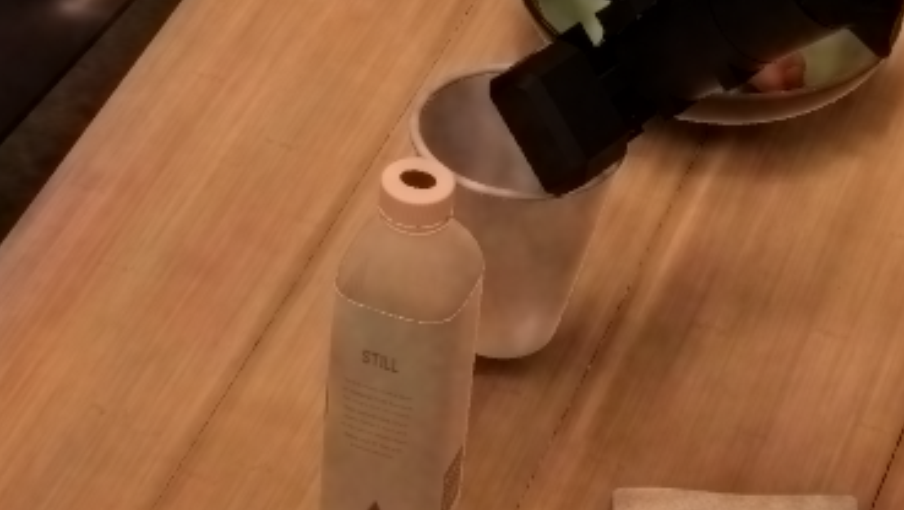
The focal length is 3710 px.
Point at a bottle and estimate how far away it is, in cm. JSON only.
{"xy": [400, 457], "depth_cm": 163.1}
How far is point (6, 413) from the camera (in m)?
1.735
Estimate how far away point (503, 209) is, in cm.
171.0
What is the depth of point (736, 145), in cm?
197.7
